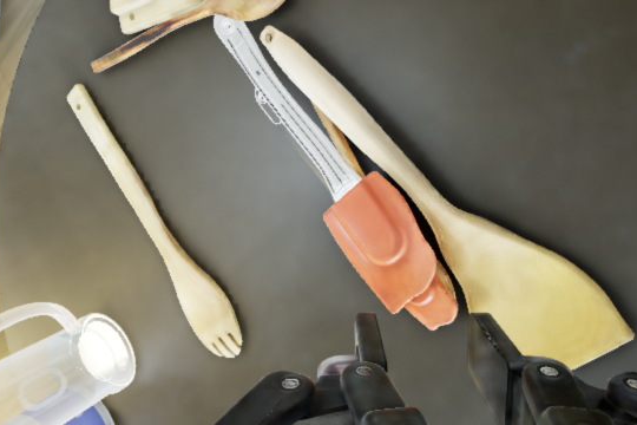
In the robot's wrist image, does the tool tip move up or down to aim at the brown spoon at column 245, row 14? -> To face the brown spoon at column 245, row 14 head-on, the arm should shift in its camera frame up.
In the robot's wrist image, does the tool tip move up or down to aim at the red kitchen utensil at column 365, row 214? -> To face the red kitchen utensil at column 365, row 214 head-on, the arm should shift in its camera frame up.
In the robot's wrist image, does the tool tip move up or down to aim at the clear mug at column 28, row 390? -> To face the clear mug head-on, the arm should shift in its camera frame down.
In the robot's wrist image, does the tool tip move up or down to aim at the surface at column 529, row 174? -> To face the surface at column 529, row 174 head-on, the arm should shift in its camera frame up.
In the robot's wrist image, does the tool tip move up or down to aim at the surface at column 256, row 102? -> To face the surface at column 256, row 102 head-on, the arm should shift in its camera frame up.
How close are the fingertips to the wooden utensil at column 578, row 309, distance-wise? -> The straight-line distance between the gripper tips and the wooden utensil at column 578, row 309 is 17.8 cm.
What's the approach-axis offset to the brown spoon at column 245, row 14 from the fingertips? -> Along the gripper's pointing direction, the brown spoon at column 245, row 14 lies ahead of the fingertips by 20.7 cm.
